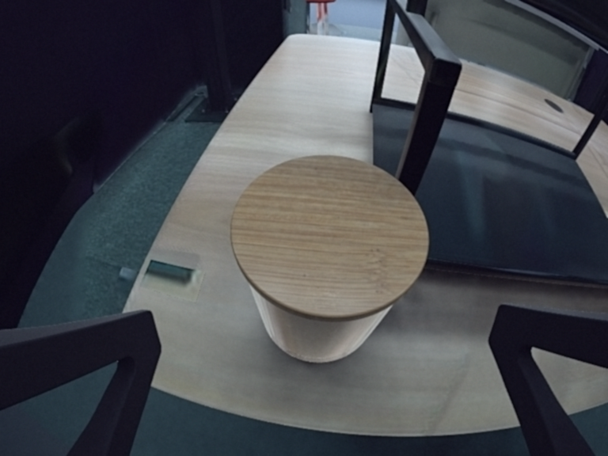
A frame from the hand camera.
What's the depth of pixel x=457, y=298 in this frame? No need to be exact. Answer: ~17 centimetres
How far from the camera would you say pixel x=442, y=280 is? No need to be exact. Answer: ~17 centimetres
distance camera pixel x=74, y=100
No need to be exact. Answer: ~76 centimetres
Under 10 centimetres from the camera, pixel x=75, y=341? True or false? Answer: True
